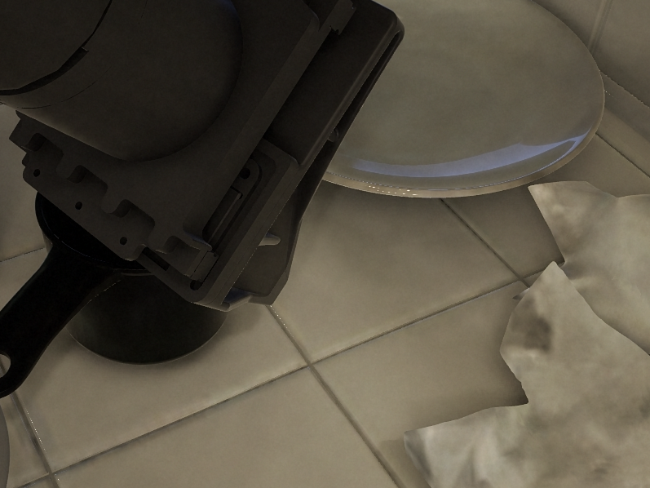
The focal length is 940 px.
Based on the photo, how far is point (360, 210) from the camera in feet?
1.50

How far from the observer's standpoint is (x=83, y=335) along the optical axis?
1.206ft

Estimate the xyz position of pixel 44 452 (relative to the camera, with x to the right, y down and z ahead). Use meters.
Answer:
(-0.103, 0.077, 0.345)

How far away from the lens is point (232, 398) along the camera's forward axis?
0.37 m

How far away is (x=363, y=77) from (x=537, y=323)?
154mm

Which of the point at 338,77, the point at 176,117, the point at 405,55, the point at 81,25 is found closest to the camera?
the point at 81,25

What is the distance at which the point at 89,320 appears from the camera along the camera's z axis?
0.36 meters

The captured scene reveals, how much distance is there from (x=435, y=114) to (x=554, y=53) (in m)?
0.08

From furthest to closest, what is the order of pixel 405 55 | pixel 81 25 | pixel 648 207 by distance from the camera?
1. pixel 405 55
2. pixel 648 207
3. pixel 81 25

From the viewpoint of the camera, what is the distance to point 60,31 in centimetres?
19.7

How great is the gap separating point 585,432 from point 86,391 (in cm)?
19.1

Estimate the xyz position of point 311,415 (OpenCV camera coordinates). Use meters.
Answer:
(-0.005, 0.067, 0.367)

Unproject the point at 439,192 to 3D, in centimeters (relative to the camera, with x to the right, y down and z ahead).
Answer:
(5.1, -2.3, 42.3)

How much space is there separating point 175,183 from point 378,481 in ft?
0.50

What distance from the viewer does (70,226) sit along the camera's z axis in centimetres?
38.7

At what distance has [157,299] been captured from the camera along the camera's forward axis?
344 millimetres

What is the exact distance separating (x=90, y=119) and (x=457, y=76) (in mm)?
337

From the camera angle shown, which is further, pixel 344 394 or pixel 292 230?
pixel 344 394

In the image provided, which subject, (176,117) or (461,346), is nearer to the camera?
(176,117)

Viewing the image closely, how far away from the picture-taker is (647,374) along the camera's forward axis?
37.6 centimetres

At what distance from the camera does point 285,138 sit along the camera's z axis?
0.891ft

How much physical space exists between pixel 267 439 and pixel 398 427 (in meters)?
0.05

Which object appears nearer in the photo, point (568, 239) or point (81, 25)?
point (81, 25)
